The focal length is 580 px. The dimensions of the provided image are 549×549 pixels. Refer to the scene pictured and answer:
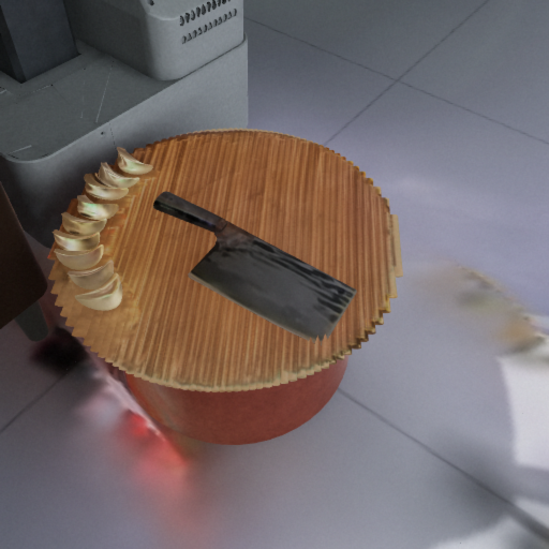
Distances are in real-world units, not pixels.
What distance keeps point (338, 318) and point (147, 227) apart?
0.928 ft

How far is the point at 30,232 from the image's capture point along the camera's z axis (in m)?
0.968

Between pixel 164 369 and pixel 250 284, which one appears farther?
pixel 250 284

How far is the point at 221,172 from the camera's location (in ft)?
2.737

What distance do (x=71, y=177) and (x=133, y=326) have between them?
0.333 metres

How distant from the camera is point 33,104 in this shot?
903 millimetres

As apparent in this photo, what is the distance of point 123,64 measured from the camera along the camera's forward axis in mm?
981

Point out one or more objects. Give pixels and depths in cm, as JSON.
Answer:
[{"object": "dark steel cleaver", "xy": [299, 311], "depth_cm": 67.8}, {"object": "dumpling", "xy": [92, 256], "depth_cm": 70.6}]

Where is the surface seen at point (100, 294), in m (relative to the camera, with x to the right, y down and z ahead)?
(-0.200, 0.023, 0.660)

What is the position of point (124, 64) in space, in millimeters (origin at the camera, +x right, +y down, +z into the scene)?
(-255, -357, 981)

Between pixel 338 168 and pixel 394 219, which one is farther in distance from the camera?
pixel 338 168

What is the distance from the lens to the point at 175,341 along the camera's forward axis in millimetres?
653

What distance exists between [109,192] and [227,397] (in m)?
0.317

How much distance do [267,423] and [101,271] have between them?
1.028 ft

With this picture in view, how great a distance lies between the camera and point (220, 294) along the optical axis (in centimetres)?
69.0

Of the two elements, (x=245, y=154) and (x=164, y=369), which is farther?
(x=245, y=154)

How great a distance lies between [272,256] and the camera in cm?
72.4

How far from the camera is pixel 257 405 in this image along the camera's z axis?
78.2 cm
